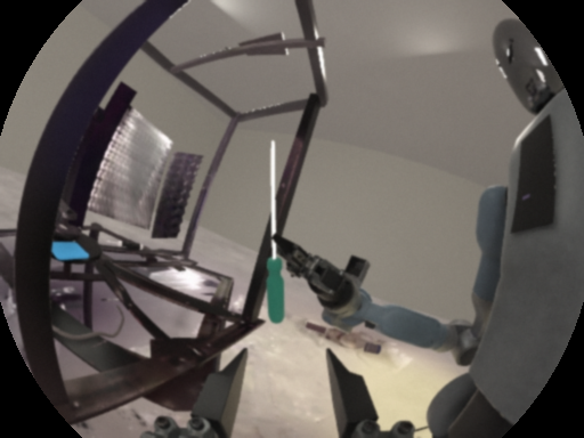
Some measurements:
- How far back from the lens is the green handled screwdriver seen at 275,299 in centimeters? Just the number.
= 25.0
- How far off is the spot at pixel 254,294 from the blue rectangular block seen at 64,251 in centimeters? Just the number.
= 31.5
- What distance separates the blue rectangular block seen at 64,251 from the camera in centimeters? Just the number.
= 15.5
